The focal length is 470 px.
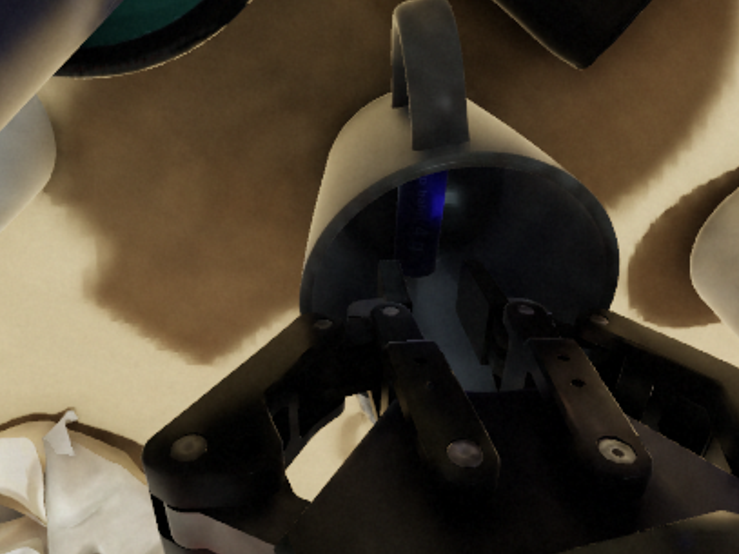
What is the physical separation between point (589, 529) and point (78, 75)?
0.117 meters

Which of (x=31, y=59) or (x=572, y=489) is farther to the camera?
(x=572, y=489)

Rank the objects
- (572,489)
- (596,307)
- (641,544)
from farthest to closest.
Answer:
(596,307)
(572,489)
(641,544)

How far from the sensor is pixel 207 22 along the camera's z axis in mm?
86

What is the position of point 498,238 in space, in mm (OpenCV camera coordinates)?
(54, -15, 195)

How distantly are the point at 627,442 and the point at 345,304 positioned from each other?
4.18 inches

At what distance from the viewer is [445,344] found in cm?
17.6

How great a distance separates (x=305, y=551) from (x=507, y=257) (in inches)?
5.64

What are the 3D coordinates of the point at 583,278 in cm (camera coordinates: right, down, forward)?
(6.5, 0.1, 14.2)

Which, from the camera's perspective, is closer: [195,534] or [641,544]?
[641,544]

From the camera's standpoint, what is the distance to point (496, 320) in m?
0.136

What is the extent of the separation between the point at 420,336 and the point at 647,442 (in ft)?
0.167

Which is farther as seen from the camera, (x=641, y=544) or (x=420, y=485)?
(x=420, y=485)

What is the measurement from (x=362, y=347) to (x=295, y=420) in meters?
0.025

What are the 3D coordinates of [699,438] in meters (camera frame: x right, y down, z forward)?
(0.080, 0.039, 0.112)

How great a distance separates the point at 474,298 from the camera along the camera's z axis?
0.503 ft

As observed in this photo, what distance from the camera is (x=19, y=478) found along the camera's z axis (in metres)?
0.247

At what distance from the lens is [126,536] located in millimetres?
252

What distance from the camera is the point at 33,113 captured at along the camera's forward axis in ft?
0.561

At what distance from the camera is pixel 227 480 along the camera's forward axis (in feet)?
0.250

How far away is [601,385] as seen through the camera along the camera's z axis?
0.092m

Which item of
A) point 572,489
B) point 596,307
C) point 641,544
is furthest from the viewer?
point 596,307

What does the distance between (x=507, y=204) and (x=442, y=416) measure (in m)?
0.130
